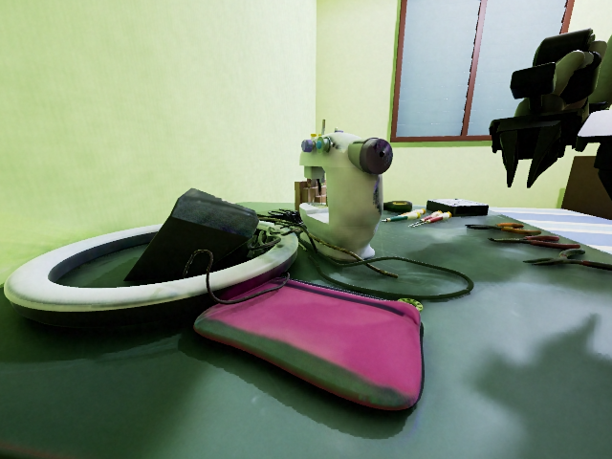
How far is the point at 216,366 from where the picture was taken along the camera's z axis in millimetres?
168

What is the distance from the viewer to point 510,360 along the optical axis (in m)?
0.174

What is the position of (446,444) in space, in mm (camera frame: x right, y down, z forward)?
(66, 101, 122)

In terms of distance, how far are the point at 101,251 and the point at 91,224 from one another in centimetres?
4.8

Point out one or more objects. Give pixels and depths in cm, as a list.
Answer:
- dark green cord [422, 297]: 24.5 cm
- white ring light [142, 301]: 18.7 cm
- pink zip pouch [383, 340]: 16.5 cm
- white mini sewing machine [351, 194]: 31.1 cm

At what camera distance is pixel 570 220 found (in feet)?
5.450

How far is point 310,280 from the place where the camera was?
0.943 feet

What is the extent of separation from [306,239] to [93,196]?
31.5 cm

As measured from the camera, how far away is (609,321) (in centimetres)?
21.5

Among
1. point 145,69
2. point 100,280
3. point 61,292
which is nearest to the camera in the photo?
point 61,292

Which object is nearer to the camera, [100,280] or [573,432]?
[573,432]

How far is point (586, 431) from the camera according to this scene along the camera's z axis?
0.128 m

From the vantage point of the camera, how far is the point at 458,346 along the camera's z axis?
0.610 ft

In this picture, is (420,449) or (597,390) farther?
(597,390)

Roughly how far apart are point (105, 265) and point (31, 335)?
0.474 ft

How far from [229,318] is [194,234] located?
0.413 ft

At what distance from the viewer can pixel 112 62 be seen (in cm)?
38.6

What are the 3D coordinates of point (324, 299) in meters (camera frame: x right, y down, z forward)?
(0.015, 0.058, 0.213)
